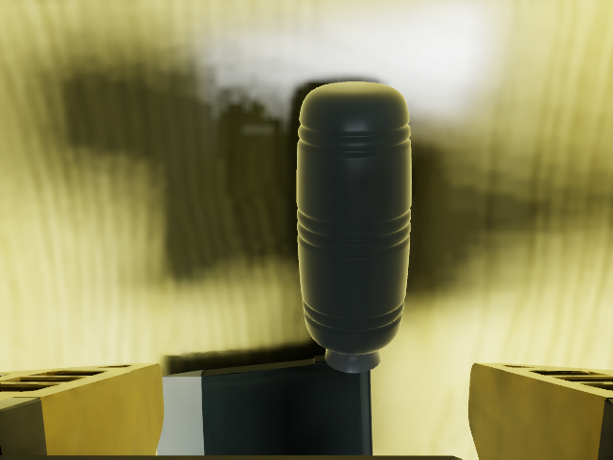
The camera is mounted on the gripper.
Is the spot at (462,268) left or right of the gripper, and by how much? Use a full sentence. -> The off-center distance of the spot at (462,268) from the gripper centerline is 50 mm right.
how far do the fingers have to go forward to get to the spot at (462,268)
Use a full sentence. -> Counting only the direction the gripper points, the spot at (462,268) is ahead of the jaw tips by 81 mm.
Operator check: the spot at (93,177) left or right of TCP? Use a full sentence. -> For alignment with the spot at (93,177), the direction of travel is left.
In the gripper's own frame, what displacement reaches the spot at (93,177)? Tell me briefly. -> You'd move 71 mm left, 33 mm up and 81 mm forward.
